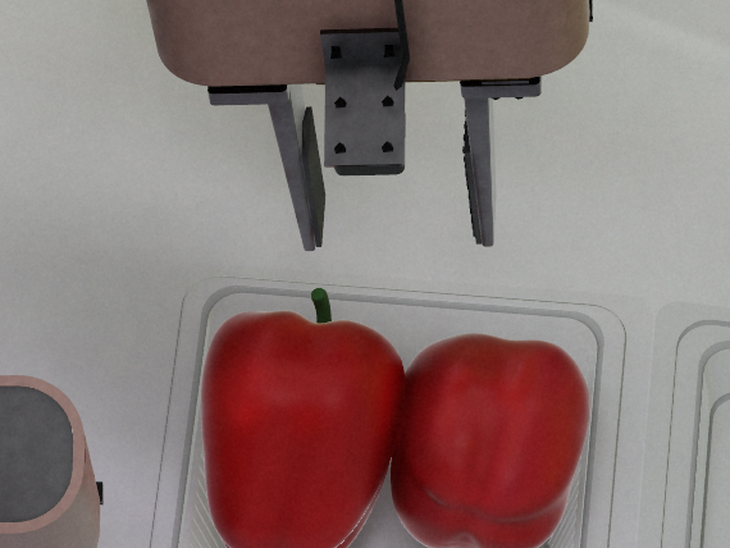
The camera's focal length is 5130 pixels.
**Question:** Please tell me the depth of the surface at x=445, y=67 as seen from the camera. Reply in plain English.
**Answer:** The depth is 1.7 meters.

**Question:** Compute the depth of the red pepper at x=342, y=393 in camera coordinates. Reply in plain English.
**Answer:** Somewhere near 1.9 meters.

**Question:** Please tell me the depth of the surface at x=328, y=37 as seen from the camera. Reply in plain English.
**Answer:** Roughly 1.7 meters.

